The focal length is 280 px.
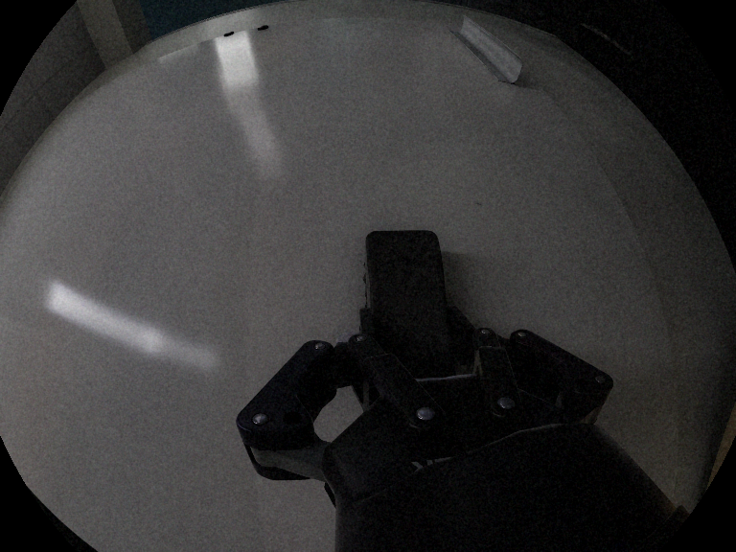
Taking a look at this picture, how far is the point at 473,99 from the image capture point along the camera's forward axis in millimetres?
314

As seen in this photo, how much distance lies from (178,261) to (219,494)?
188 millimetres

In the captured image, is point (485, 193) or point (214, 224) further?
point (485, 193)

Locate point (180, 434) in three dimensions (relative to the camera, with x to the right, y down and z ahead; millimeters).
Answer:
(-134, 113, 143)

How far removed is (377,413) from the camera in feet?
0.26

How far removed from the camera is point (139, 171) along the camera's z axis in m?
0.25

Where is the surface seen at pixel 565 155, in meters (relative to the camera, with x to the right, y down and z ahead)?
(0.263, -0.160, 0.277)

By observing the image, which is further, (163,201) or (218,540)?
(163,201)

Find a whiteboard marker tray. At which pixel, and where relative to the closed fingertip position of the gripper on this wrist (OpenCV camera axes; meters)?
[507,60], offset (0.229, -0.420, 0.178)

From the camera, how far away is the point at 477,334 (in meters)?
0.12

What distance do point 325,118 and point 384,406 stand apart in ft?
0.98

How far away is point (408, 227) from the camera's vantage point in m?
0.22

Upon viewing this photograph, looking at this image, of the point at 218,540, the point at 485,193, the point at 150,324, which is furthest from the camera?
the point at 485,193

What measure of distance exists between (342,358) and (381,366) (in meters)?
0.03

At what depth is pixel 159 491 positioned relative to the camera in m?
0.12

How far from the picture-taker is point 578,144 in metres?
0.29

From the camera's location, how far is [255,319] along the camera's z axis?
18.2 centimetres

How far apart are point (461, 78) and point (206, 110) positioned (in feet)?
1.28
